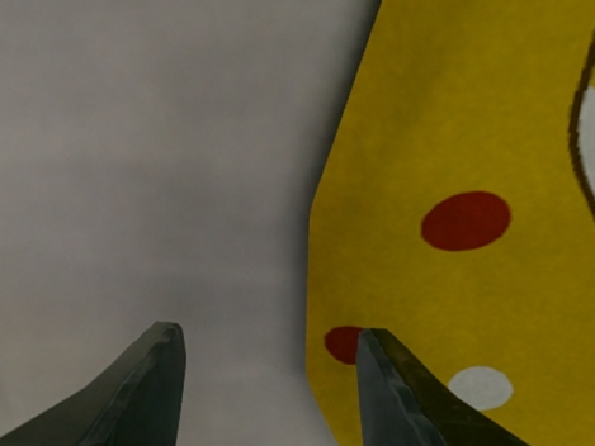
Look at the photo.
What's the distance to the point at (379, 357) from the camera position? Answer in m. -> 0.123
Compared with the point at (272, 336), is the point at (199, 138) closer to the camera? -> yes
what is distance of the point at (76, 361) to the camera
Answer in m. -> 0.197
The point at (491, 250) — depth? Answer in m. -> 0.145
Range to the point at (407, 341)? Answer in m. -> 0.162
Give the 3D distance separating the point at (379, 357) and the point at (491, 250). Answer in m. -> 0.036
